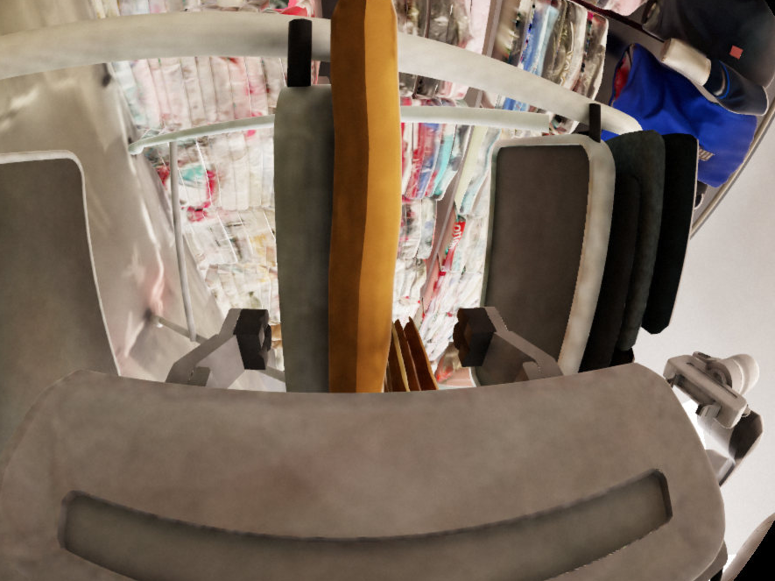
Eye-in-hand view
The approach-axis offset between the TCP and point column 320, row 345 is 1.7 centimetres.
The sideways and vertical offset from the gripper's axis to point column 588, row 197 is 20.1 centimetres right and 1.6 centimetres up.
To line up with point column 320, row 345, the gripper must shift left.
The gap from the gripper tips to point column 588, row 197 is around 23.9 centimetres.
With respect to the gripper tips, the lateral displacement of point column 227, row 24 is 6.6 centimetres left.
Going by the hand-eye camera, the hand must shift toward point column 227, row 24 up.
